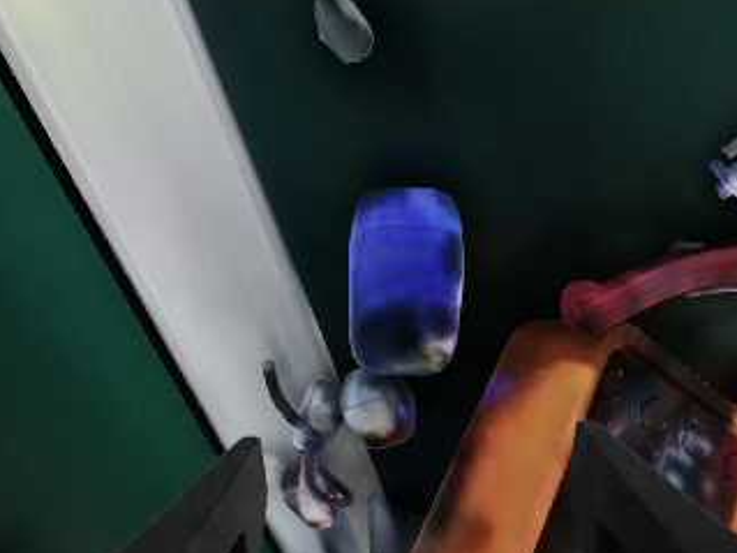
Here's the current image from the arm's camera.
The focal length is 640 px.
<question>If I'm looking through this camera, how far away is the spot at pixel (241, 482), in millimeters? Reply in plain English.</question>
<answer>Roughly 98 mm from the viewpoint.</answer>
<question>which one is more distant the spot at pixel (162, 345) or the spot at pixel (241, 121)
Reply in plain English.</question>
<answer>It would be the spot at pixel (162, 345).</answer>
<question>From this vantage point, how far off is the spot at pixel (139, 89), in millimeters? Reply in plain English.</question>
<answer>Depth: 167 mm.</answer>
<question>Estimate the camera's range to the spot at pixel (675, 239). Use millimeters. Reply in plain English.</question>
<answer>That's 185 mm.</answer>
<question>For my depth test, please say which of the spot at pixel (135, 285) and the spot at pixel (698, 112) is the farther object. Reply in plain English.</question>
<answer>That's the spot at pixel (135, 285).</answer>
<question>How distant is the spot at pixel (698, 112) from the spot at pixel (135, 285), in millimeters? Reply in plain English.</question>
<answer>It comes to 171 mm.</answer>
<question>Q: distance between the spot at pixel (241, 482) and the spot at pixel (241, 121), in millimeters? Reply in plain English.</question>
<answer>Around 104 mm.</answer>
